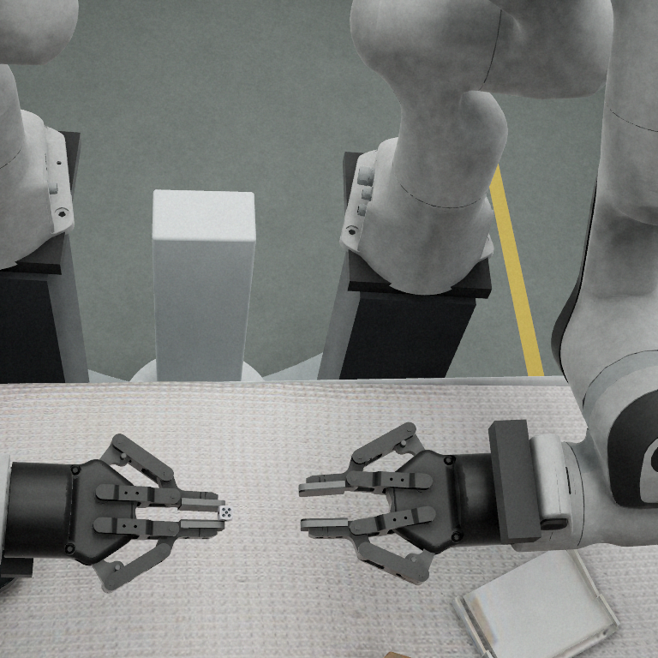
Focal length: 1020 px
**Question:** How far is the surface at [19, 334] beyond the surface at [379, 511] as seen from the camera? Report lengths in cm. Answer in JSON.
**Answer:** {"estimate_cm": 19.8}

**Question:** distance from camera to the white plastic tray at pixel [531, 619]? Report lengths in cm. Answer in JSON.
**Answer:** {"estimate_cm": 100.7}

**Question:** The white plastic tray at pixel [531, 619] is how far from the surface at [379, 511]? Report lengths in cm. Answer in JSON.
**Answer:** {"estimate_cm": 18.3}

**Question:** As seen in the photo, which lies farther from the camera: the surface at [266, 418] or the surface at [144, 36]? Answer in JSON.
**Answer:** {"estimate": "surface at [144, 36]"}

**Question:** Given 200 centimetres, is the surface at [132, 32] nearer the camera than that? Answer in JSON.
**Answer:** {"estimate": false}

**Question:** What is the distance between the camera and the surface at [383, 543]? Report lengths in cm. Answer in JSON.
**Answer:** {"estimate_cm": 103.7}

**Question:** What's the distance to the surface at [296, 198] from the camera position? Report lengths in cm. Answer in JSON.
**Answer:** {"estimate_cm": 216.1}

